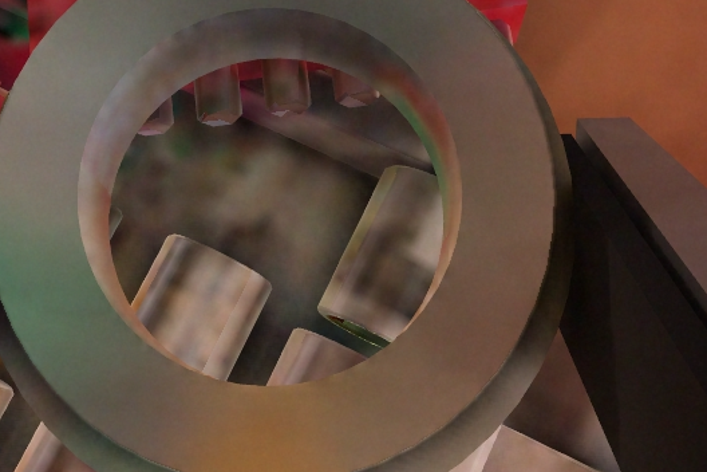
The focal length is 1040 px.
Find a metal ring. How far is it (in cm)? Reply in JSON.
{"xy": [443, 350], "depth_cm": 6.0}
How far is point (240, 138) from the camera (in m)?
0.155
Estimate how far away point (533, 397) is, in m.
0.150
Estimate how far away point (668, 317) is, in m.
0.053
